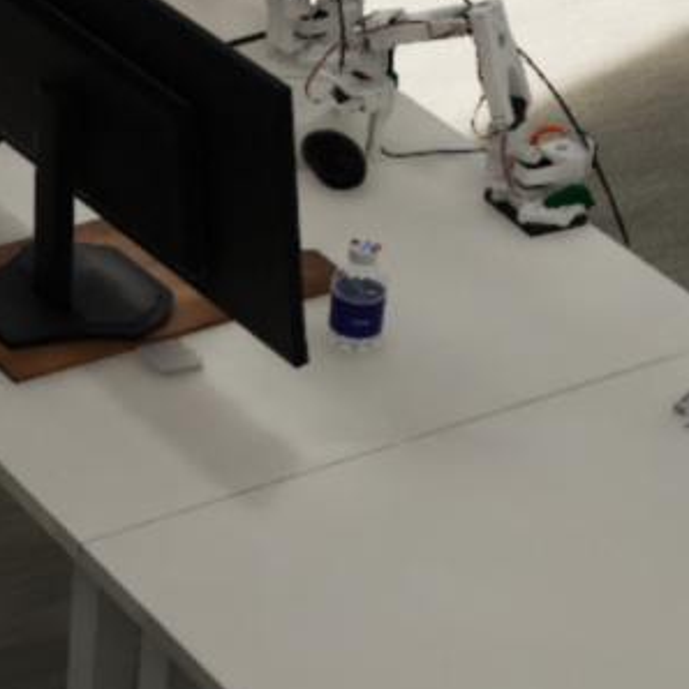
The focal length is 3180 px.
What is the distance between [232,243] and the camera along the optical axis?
3196 mm

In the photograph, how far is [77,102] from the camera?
3289 mm

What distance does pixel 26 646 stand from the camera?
4.123 metres

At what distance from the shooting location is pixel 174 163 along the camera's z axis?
3.179m

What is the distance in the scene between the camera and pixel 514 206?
3714 millimetres

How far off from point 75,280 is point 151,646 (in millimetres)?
511

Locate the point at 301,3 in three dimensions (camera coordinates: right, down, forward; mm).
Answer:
(-53, -425, 3951)

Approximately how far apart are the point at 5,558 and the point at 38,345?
0.965 metres

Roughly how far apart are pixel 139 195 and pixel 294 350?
0.244 metres

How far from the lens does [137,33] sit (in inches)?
125.21

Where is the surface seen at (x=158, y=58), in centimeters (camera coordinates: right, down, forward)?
(-18.6, -28.5, 316.6)

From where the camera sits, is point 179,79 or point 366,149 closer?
point 179,79

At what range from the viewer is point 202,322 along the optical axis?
344.2 cm

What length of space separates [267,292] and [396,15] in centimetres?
63.8

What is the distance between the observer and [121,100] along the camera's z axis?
3.219m

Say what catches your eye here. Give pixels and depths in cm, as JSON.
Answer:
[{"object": "water bottle", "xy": [357, 299], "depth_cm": 339.1}, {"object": "black computer mouse", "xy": [341, 160], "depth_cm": 374.5}]
